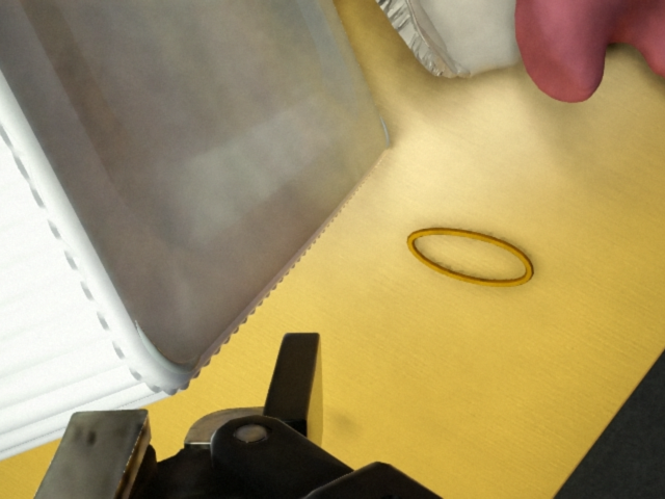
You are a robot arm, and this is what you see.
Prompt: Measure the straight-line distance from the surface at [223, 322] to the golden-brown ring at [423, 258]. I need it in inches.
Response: 9.4

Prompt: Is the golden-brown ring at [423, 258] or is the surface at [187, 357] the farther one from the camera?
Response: golden-brown ring at [423, 258]

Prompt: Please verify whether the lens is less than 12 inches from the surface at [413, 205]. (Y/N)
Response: N.

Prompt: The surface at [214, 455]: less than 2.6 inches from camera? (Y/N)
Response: N.

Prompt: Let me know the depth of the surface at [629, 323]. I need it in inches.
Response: 15.8

